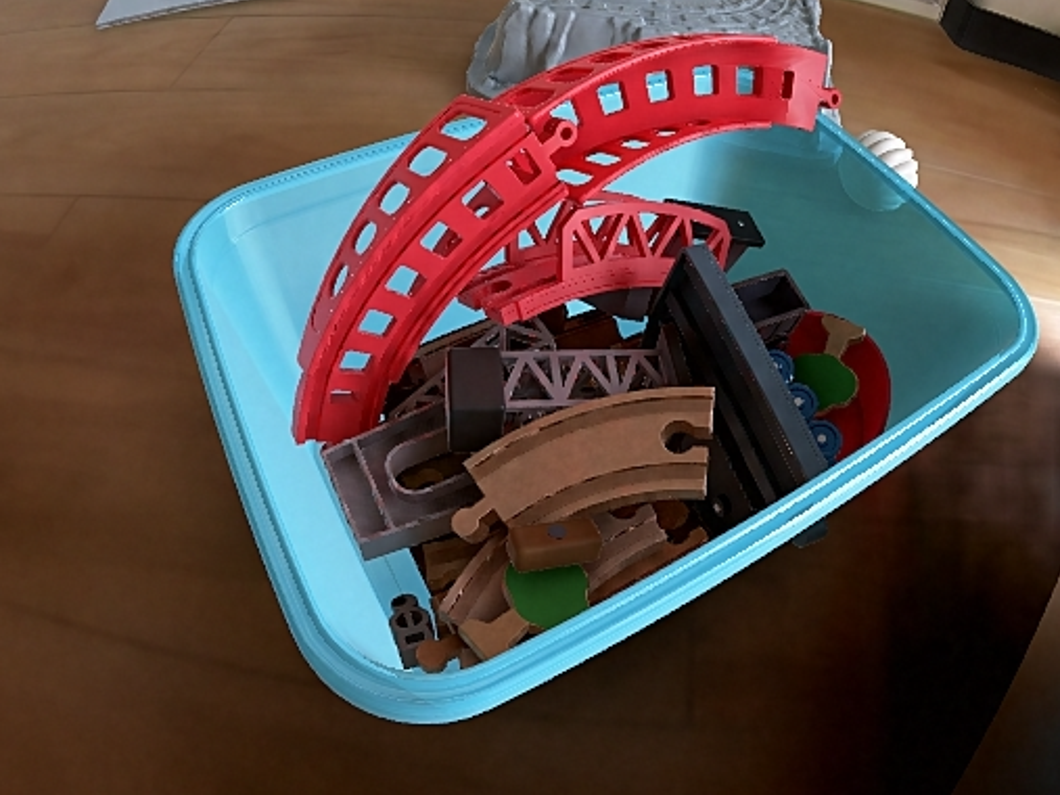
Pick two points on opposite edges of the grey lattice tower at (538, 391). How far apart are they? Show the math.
Actual span ≈ 9.7 cm
Opposite edges: (445, 401), (689, 375)
Span in the image = √((689 − 445)² + (401 − 375)²) = 245 px
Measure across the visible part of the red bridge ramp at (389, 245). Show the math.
Actual span ≈ 5.4 cm
Opposite edges: (355, 217), (453, 298)
Span in the image = √((453 − 355)² + (298 − 217)²) = 127 px
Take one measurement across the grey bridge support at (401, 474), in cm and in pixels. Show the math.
Actual span ≈ 5.3 cm
Opposite edges: (381, 424), (428, 539)
Span in the image = √((428 − 381)² + (539 − 424)²) = 124 px
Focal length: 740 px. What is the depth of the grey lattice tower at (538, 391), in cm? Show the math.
Distance = focal length × actual span / span in the image = 740 × 9.7 / 245 = 29.3 cm
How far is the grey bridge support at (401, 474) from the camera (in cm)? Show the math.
Distance = focal length × actual span / span in the image = 740 × 5.3 / 124 = 31.6 cm
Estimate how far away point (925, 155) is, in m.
0.59
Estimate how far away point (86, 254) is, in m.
0.45
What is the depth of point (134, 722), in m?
0.27
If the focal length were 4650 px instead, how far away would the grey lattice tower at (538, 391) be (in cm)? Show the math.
Distance = focal length × actual span / span in the image = 4650 × 9.7 / 245 = 184.1 cm
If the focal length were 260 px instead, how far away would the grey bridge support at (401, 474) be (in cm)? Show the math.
Distance = focal length × actual span / span in the image = 260 × 5.3 / 124 = 11.1 cm
